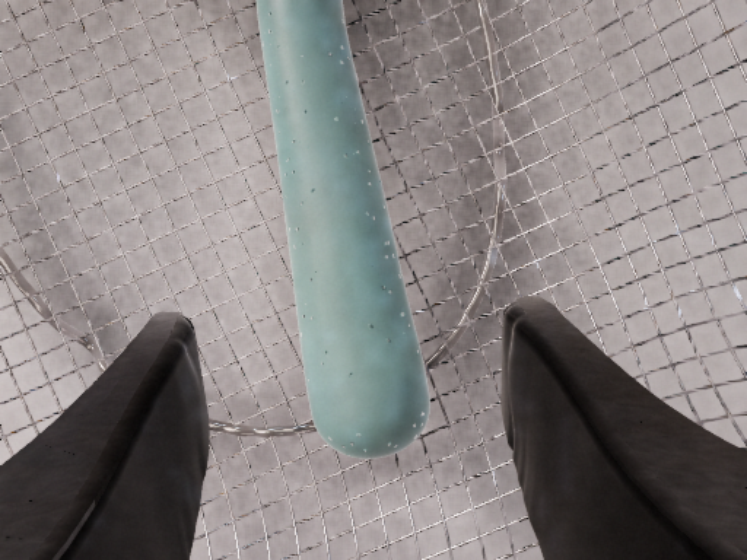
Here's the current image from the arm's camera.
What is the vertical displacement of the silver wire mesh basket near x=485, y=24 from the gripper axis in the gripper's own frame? In the gripper's frame, the silver wire mesh basket near x=485, y=24's up/down displacement from the approach line is 33 mm up.
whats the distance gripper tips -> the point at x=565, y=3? Right now, the point at x=565, y=3 is 106 mm from the gripper tips.
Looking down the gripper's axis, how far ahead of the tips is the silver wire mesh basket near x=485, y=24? Measured along the approach axis, the fingertips are short of the silver wire mesh basket near x=485, y=24 by 73 mm.
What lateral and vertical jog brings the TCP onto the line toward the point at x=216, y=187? The lateral and vertical move bringing the gripper in line with the point at x=216, y=187 is 28 mm left and 0 mm up.
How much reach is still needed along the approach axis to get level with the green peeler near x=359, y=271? The approach-axis offset between the TCP and the green peeler near x=359, y=271 is 31 mm.
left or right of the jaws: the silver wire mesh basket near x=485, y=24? The side of the gripper that the silver wire mesh basket near x=485, y=24 is on is the right.
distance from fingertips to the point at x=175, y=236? Measured at the fingertips, my distance to the point at x=175, y=236 is 79 mm.
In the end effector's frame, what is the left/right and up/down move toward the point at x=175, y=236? In the tool frame, pointing the fingers straight at the point at x=175, y=236 calls for a shift of 39 mm left and 13 mm down.
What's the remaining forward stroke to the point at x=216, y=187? For the fingertips to be even with the point at x=216, y=187, the arm must advance 64 mm.
